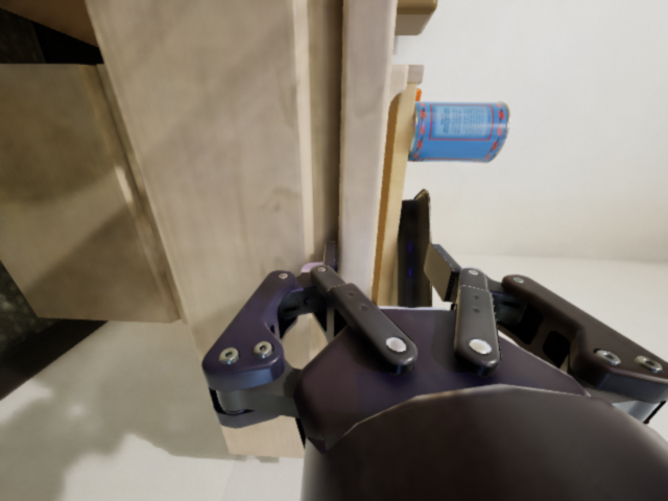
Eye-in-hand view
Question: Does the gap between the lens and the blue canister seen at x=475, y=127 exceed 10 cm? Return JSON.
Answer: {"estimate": true}

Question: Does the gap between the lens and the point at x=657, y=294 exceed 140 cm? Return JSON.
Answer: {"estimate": false}

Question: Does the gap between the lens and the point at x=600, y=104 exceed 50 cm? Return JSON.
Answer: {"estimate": true}

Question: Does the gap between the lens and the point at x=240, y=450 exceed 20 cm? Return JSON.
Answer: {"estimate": true}

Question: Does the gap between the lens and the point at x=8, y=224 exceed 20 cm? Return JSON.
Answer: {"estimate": true}

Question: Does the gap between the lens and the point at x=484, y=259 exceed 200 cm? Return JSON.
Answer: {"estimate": false}

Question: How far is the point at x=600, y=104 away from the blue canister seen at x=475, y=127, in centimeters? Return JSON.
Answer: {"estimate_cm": 89.2}

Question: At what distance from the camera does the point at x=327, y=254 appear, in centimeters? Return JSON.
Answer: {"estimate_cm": 14.3}

